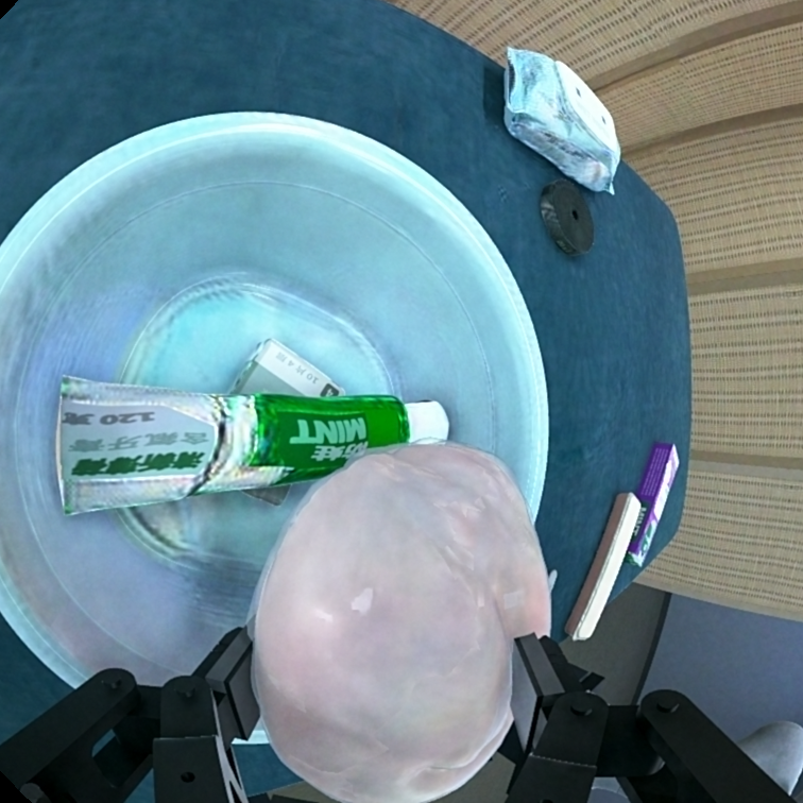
Forward distance along the gripper's axis, fingertips to the dark round disc at 562,228? Spell it out. -> Two hundred thirty-seven millimetres
What's the planar correction from the current tool axis to the dark round disc at 562,228? Spell it out. -> Right by one hundred fifty-two millimetres and up by two hundred fifty millimetres
